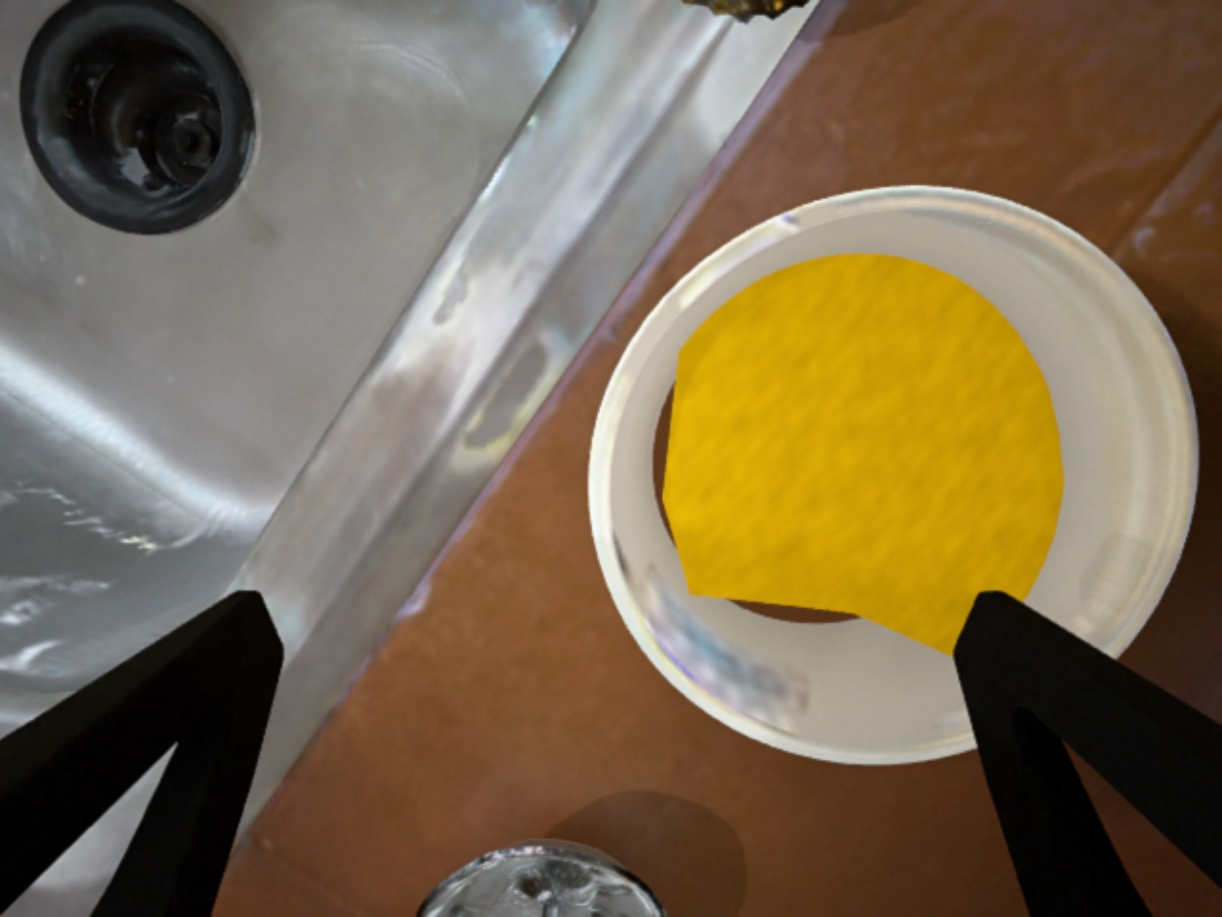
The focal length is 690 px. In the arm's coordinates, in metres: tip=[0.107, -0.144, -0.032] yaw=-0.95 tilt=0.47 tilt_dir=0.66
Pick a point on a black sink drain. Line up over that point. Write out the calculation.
Black sink drain: pixel (138, 88)
Spot straight below the gripper: (621, 537)
Error right in the picture ~ -0.264 m
Error up in the picture ~ 0.178 m
Picture right, in the arm's axes = (cos(yaw), sin(yaw)) = (cos(-0.95), sin(-0.95)) = (0.582, -0.813)
Picture up, in the arm's axes = (-sin(yaw), cos(yaw)) = (0.813, 0.582)
Move = error right * picture right + error up * picture up = -0.264 * (0.582, -0.813) + 0.178 * (0.813, 0.582) = (-0.009, 0.318) m
Target = tip + move = (0.107, -0.144) + (-0.009, 0.318) = (0.098, 0.174) m
Distance to move = sqrt((-0.009)**2 + 0.318**2) = 0.318 m
Already lined up (within 0.02 m)? 0.318 >= 0.02, so no
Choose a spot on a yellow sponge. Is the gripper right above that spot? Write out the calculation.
Yellow sponge: pixel (850, 383)
Spot straight below the gripper: (621, 537)
Error right in the picture ~ 0.049 m
Error up in the picture ~ 0.031 m
Picture right, in the arm's axes = (cos(yaw), sin(yaw)) = (cos(-0.95), sin(-0.95)) = (0.582, -0.813)
Picture up, in the arm's axes = (-sin(yaw), cos(yaw)) = (0.813, 0.582)
Move = error right * picture right + error up * picture up = 0.049 * (0.582, -0.813) + 0.031 * (0.813, 0.582) = (0.054, -0.022) m
Target = tip + move = (0.107, -0.144) + (0.054, -0.022) = (0.161, -0.166) m
Distance to move = sqrt(0.054**2 + (-0.022)**2) = 0.058 m
Lined up (within 0.02 m)? 0.058 >= 0.02, so no
